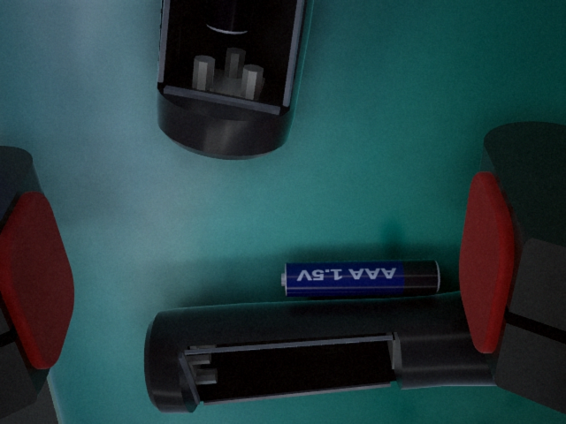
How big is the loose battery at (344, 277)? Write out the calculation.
Physical size ~ 4.4 cm
Endpoints: (281, 279), (439, 276)
Size in the image = sqrt((439 - 281)**2 + (279 - 276)**2) = 158 px
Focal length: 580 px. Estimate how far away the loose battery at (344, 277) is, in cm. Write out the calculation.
Depth = focal length * physical size / size in the image = 580 * 4.4 / 158 = 16.2 cm
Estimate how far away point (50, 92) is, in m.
0.143
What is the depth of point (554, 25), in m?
0.134
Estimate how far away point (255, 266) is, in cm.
17.2
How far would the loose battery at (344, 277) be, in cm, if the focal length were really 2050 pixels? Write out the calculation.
Depth = focal length * physical size / size in the image = 2050 * 4.4 / 158 = 57.1 cm
